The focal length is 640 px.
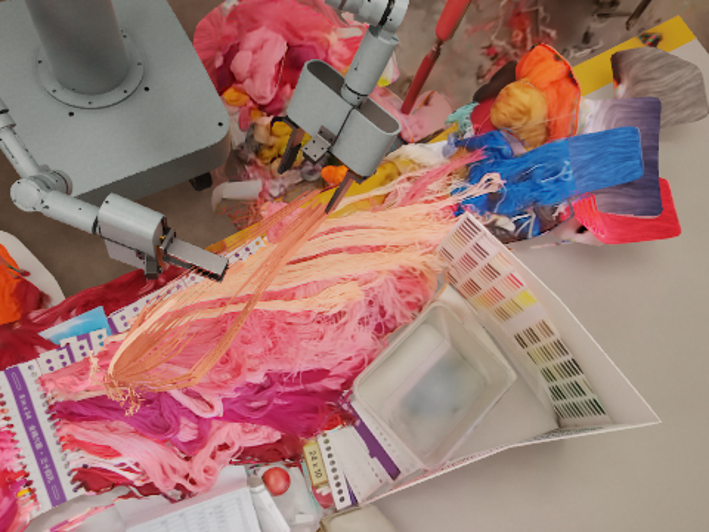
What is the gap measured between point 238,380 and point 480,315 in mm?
521

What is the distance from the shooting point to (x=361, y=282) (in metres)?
1.224

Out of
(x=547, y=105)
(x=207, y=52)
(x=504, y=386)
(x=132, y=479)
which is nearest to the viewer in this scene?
(x=132, y=479)

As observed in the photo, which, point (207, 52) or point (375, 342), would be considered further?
point (207, 52)

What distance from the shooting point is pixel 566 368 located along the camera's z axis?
3.866 ft

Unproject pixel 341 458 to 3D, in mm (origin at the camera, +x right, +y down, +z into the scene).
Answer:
(-23, 365, 1209)

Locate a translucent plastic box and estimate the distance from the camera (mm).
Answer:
[460,387], 1268 mm

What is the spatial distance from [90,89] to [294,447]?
991 millimetres

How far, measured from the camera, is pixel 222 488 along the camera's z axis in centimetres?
115.0

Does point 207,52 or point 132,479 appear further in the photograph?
point 207,52

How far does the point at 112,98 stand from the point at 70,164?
0.651 feet

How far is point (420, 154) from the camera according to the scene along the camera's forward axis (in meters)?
1.441

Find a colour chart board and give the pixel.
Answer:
(499, 282)

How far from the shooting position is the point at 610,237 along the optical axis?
130.3 cm

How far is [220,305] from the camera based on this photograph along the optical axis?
3.889ft

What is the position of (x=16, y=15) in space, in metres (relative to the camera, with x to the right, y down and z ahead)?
(-0.836, -0.622, 1.625)

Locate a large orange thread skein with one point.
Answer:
(315, 216)

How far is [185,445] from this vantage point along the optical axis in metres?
1.131

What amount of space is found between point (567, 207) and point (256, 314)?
2.180ft

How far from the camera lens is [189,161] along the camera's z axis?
163.3 centimetres
